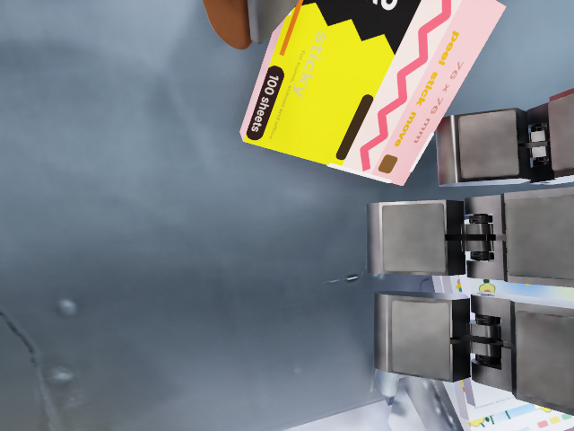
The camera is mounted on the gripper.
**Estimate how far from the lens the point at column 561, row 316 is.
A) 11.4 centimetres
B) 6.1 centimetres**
A)

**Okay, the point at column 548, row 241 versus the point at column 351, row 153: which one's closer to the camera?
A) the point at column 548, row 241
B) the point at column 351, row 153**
A)

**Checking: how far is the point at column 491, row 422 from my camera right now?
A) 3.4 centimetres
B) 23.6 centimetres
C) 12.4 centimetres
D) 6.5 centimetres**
B)

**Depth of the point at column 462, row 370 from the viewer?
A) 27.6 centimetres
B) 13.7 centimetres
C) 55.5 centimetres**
B)

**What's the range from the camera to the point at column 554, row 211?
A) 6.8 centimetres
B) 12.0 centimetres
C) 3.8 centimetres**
B)

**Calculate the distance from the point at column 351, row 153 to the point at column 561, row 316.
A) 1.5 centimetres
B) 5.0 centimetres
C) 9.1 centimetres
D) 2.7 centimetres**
C)

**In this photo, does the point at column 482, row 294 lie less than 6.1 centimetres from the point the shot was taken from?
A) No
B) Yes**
A)

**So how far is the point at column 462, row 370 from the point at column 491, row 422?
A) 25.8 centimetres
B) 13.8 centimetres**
B)

